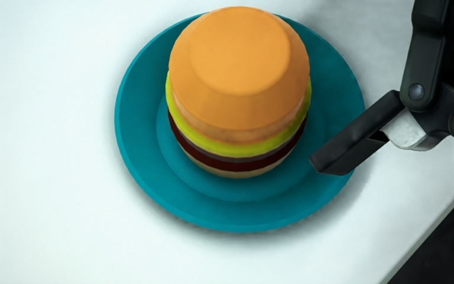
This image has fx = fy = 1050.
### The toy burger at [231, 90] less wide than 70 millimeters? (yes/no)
yes

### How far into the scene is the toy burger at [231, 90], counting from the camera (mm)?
351

